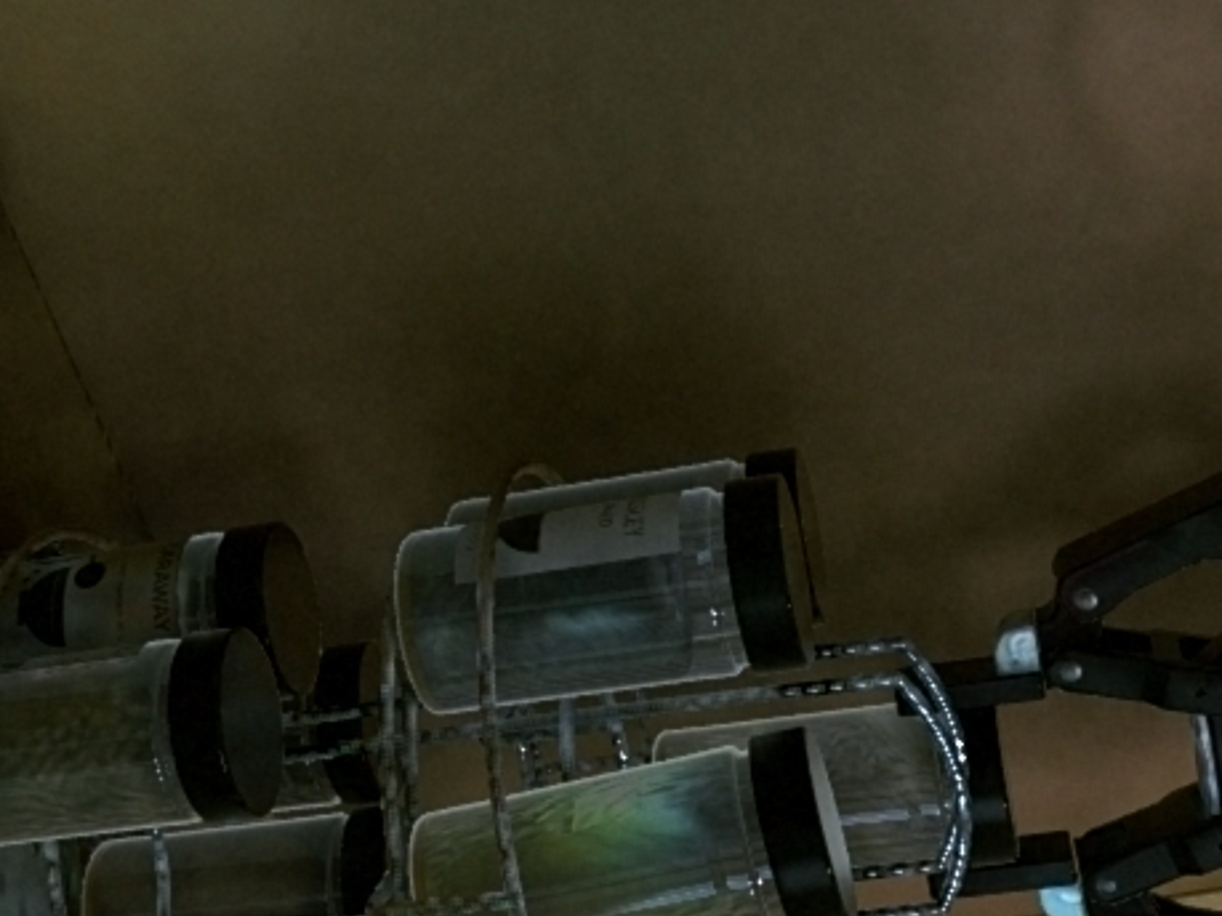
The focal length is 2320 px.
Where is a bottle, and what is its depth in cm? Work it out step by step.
Position in the image: (560, 616)
Endpoints: (598, 503), (622, 689)
Apparent size = √((622 − 598)² + (689 − 503)²) = 188 px
Physical size ≈ 4.2 cm
Depth = focal length × physical size ÷ apparent size = 2320 × 4.2 ÷ 188 = 51.8 cm
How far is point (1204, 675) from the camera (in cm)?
56.9
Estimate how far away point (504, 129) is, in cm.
57.6
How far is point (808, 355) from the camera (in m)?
0.61
